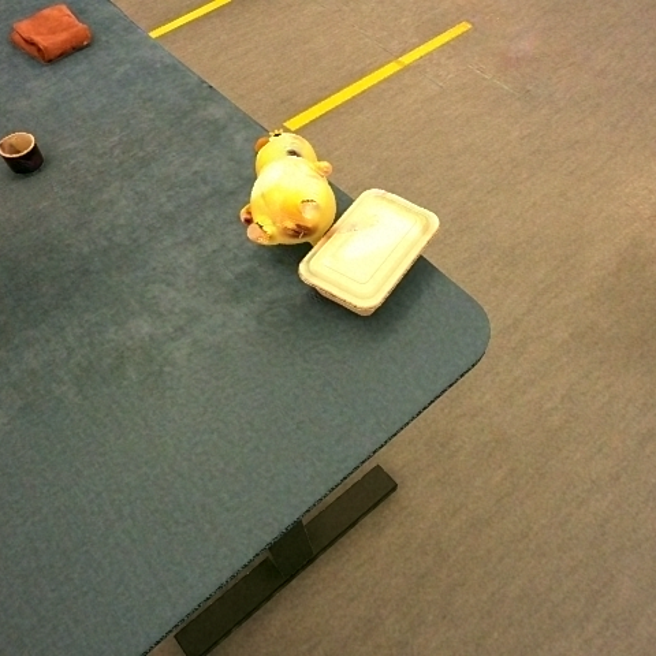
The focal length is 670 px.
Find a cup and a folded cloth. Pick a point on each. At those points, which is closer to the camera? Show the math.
Cup: pixel (23, 149), depth ≈ 112.6 cm
Folded cloth: pixel (56, 33), depth ≈ 129.5 cm
Depths: 112.6 < 129.5
Closer to the camera: cup
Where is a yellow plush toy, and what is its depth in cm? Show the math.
Pixel: (308, 200)
Edge pixels: (254, 183), (334, 201)
Size in pixels = √((334 − 254)² + (201 − 183)²) = 82 px
True size ≈ 11.6 cm
Distance = focal length × true size ÷ size in pixels = 670 × 11.6 ÷ 82 = 94.8 cm
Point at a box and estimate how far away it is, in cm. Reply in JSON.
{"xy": [369, 249], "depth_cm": 91.2}
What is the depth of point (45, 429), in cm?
84.8
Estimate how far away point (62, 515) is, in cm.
78.5
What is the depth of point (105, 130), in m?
1.163
